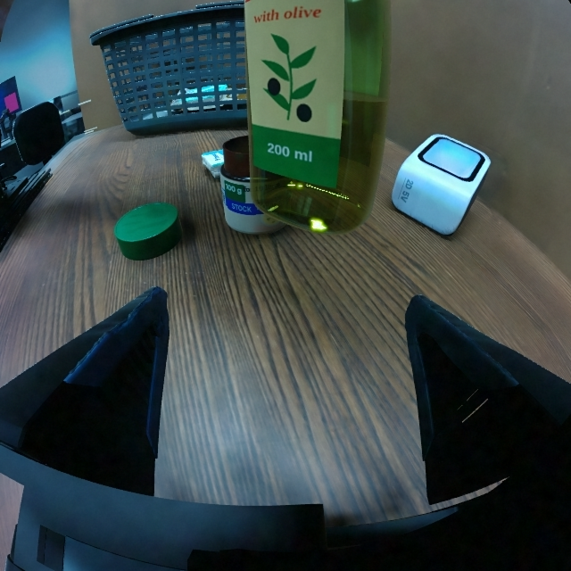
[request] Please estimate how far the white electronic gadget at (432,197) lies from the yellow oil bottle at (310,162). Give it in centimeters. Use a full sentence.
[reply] The white electronic gadget at (432,197) and the yellow oil bottle at (310,162) are 22.9 centimetres apart.
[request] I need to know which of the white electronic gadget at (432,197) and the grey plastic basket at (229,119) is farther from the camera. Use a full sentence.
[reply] Comparing how far the white electronic gadget at (432,197) and the grey plastic basket at (229,119) are from the camera, the farther is the grey plastic basket.
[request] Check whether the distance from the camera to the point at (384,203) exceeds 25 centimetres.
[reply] Yes
